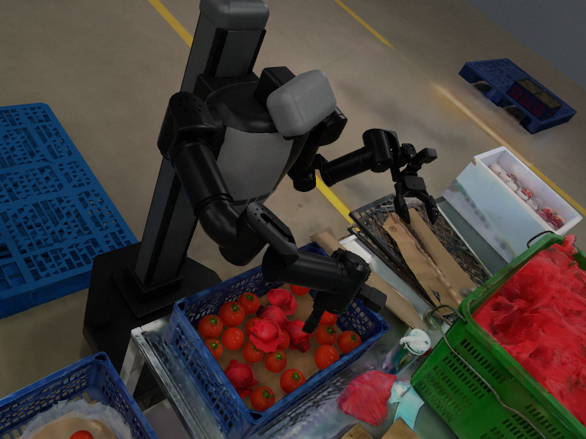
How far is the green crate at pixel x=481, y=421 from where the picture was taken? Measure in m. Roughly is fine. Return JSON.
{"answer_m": 1.3}

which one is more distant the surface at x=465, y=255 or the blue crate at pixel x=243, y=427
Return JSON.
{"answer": "surface at x=465, y=255"}

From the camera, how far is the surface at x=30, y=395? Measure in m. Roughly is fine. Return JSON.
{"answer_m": 1.2}

